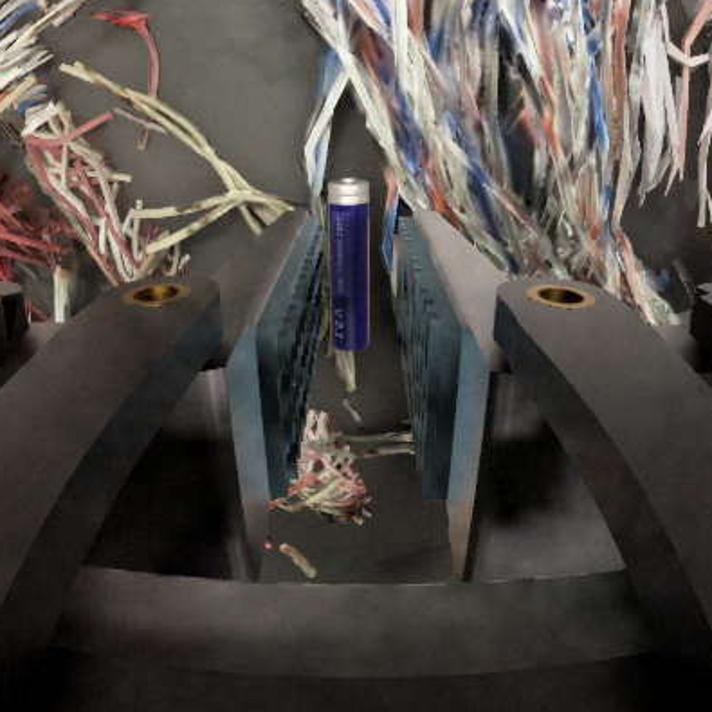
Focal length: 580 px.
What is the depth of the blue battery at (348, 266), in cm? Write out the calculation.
True size ~ 4.4 cm
Edges: (348, 177), (348, 351)
Apparent size = 351 - 177 = 174 px
Distance = focal length * true size / apparent size = 580 * 4.4 / 174 = 14.7 cm
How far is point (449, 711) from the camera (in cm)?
1.8
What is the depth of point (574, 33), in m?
0.094
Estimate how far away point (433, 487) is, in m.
0.064
